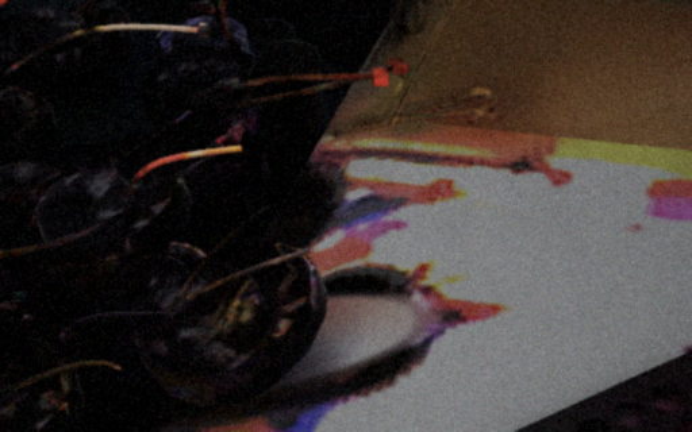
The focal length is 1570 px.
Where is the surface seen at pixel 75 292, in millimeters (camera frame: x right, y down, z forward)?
(-121, 34, 700)

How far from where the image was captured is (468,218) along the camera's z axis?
29.63 inches

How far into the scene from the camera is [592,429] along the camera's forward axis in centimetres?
62.9

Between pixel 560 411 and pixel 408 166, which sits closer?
pixel 560 411

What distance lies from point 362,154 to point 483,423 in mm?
219

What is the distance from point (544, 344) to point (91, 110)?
0.369m

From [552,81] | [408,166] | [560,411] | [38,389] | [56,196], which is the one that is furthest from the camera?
[552,81]

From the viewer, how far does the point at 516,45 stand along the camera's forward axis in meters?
0.905

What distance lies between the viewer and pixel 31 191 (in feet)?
2.512

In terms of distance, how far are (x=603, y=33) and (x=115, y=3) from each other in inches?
12.74

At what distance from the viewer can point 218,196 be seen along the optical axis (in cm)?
79.6

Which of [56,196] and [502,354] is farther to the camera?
[56,196]

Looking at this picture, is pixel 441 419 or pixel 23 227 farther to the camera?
pixel 23 227

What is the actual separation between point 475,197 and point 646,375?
15.5cm

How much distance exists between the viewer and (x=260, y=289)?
2.180 ft

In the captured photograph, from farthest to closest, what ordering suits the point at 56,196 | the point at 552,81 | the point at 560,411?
1. the point at 552,81
2. the point at 56,196
3. the point at 560,411

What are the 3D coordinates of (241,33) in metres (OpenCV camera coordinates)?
(-0.062, -0.108, 0.924)

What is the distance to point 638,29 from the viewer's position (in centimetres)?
91.9

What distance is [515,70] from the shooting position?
881mm

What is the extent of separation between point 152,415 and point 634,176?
26.6cm

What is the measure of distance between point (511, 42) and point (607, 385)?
30.9cm

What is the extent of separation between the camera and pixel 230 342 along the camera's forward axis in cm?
63.3

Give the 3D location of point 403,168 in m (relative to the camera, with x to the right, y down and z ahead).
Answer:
(0.029, -0.024, 0.790)
